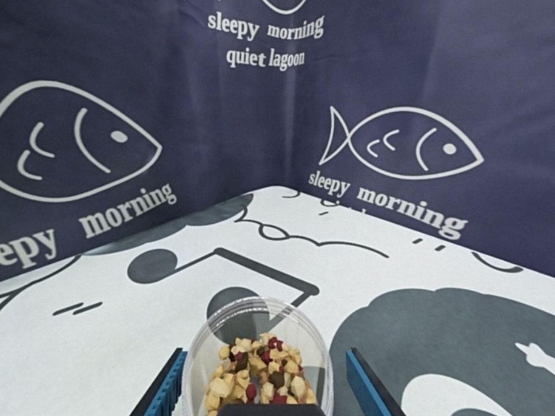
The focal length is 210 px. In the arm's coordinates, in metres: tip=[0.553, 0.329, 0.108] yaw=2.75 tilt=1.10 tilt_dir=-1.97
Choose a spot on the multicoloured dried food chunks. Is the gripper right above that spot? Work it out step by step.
Multicoloured dried food chunks: at (277, 376)
Going straight down, the gripper lands at: (266, 383)
Offset right in the image: about 0.007 m
Offset up in the image: about 0.002 m
Image right, in the arm's axes = (cos(yaw), sin(yaw)) = (cos(2.75), sin(2.75)) = (-0.924, 0.382)
Image up, in the arm's axes = (-sin(yaw), cos(yaw)) = (-0.382, -0.924)
Move = offset right * image right + offset up * image up = 0.007 * (-0.924, 0.382) + 0.002 * (-0.382, -0.924) = (-0.007, 0.001) m
Goal = tip + move = (0.553, 0.329) + (-0.007, 0.001) = (0.546, 0.330) m
Distance to move = sqrt((-0.007)^2 + 0.001^2) = 0.007 m
Lined up (within 0.02 m)? 0.007 < 0.02, so yes
